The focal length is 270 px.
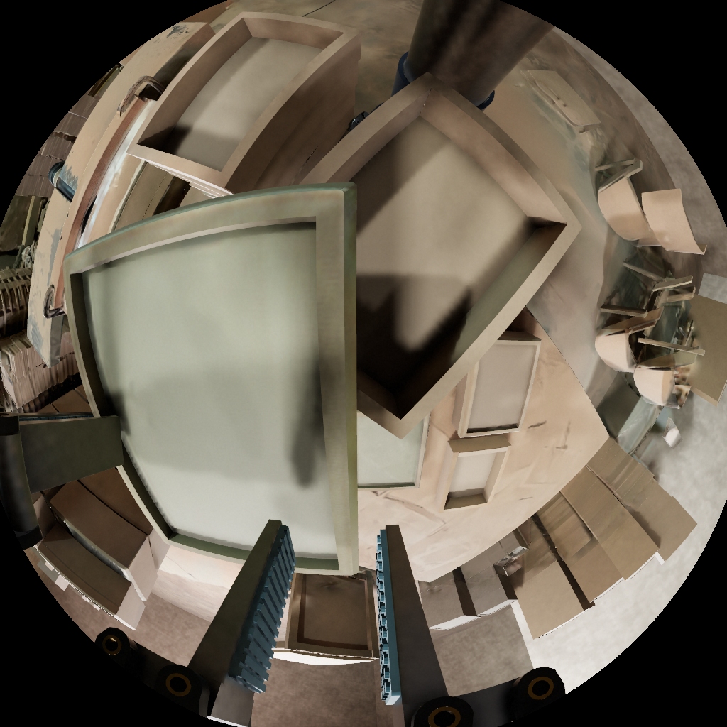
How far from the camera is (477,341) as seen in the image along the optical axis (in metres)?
0.134

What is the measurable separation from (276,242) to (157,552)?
1.474 feet

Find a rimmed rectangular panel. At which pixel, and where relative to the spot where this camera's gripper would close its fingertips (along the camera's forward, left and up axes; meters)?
(179, 321), offset (-0.007, 0.051, 0.083)

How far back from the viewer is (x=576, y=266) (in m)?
1.099

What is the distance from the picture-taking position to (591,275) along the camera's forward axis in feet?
3.650

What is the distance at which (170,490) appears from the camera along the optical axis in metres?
0.103

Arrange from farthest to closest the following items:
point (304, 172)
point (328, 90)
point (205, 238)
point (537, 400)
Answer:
point (537, 400) > point (304, 172) > point (328, 90) > point (205, 238)

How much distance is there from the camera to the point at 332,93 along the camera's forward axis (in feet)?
0.494

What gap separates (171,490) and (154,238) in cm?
11.9

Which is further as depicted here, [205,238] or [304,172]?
[304,172]

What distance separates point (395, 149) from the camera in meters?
0.126

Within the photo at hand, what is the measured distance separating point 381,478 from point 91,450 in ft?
1.487

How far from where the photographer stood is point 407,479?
1.514ft

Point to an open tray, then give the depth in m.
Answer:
(212, 130), 0.140 m

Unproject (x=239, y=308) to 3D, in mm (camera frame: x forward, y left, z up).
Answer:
(75, 38, 17)

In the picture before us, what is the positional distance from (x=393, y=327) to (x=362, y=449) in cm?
31.7

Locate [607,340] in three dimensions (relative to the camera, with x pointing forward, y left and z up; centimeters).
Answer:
(114.1, -147.8, 14.0)

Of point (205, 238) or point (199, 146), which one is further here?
point (199, 146)

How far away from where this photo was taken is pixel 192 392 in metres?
0.084
